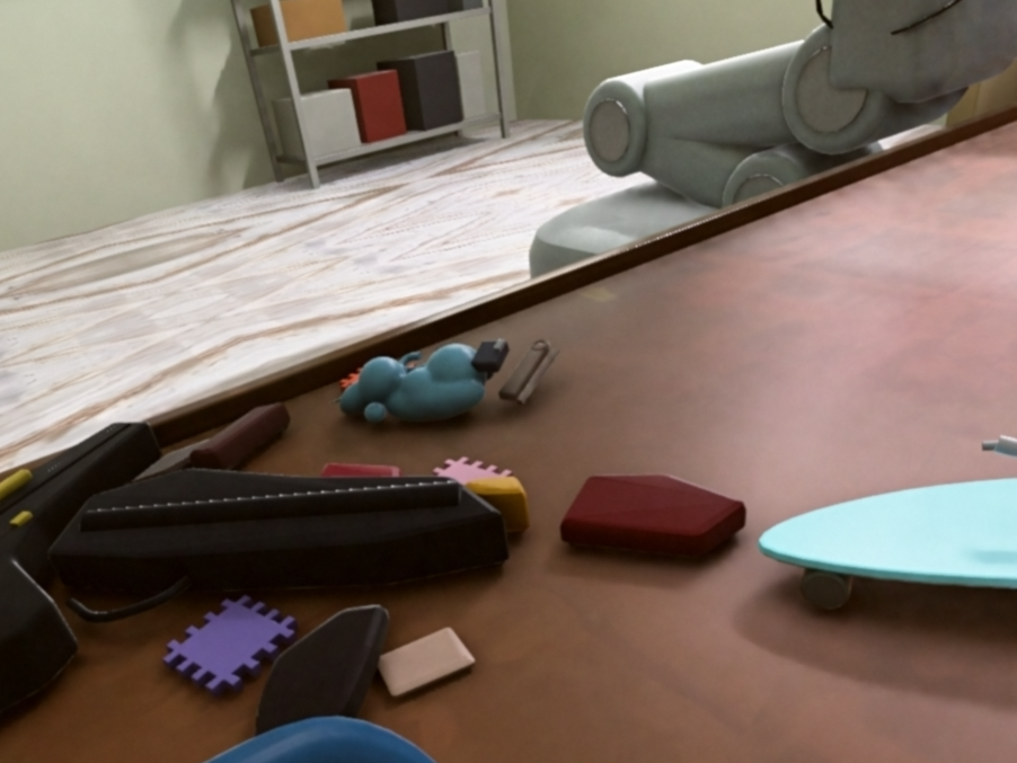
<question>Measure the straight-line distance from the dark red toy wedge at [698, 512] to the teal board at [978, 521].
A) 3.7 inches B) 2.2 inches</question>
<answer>A</answer>
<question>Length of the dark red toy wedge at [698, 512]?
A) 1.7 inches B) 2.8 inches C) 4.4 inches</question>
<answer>B</answer>
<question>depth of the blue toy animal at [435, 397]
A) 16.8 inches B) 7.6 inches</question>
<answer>A</answer>
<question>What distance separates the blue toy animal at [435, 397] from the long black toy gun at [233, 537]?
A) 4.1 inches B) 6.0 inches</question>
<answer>B</answer>
